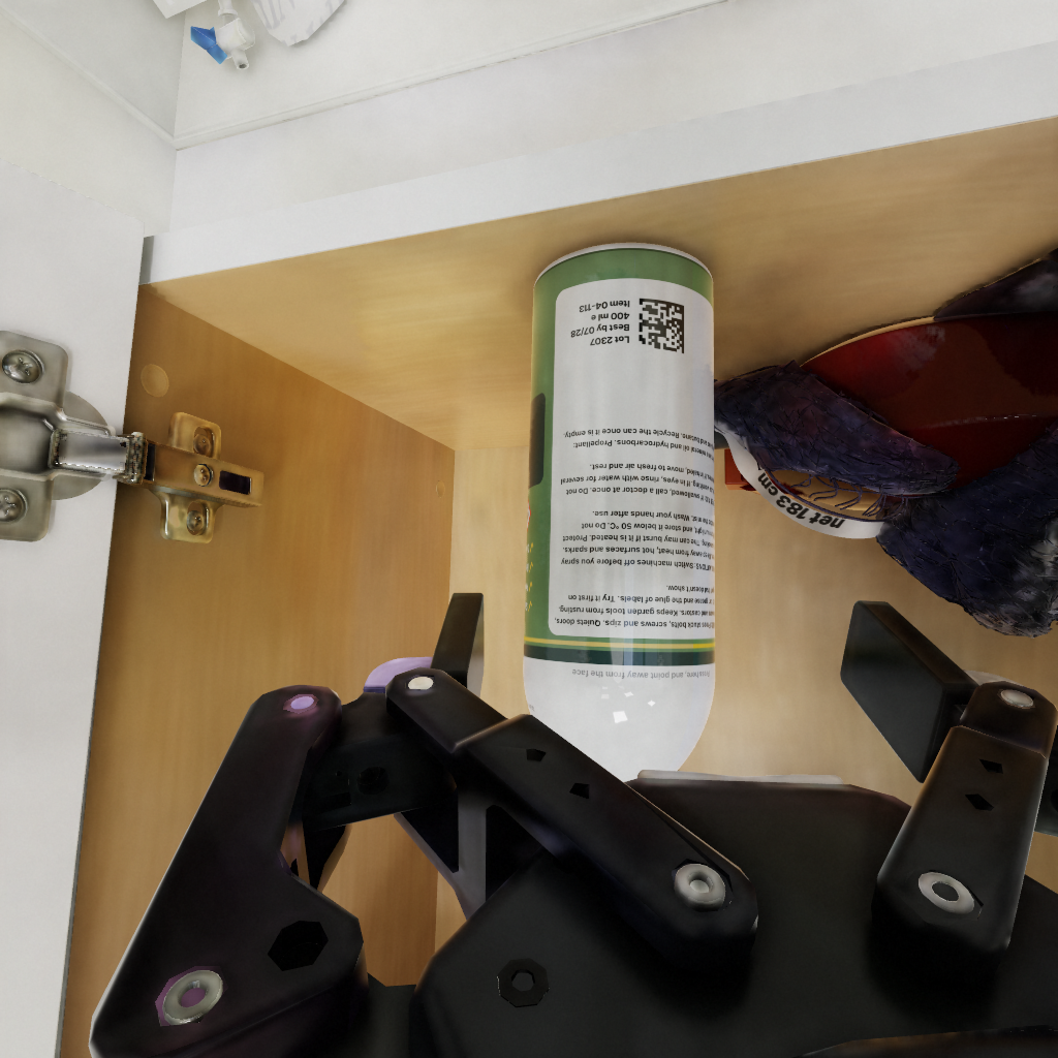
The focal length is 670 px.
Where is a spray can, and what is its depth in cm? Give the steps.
Position in the image: (643, 643)
Edges: (526, 512), (713, 512)
Size in the image = 713 - 526 = 187 px
Actual size: about 6.1 cm
Depth = focal length * actual size / size in the image = 670 * 6.1 / 187 = 21.9 cm
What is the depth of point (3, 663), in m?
0.209
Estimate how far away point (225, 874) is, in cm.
7.6
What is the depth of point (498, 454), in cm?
50.2
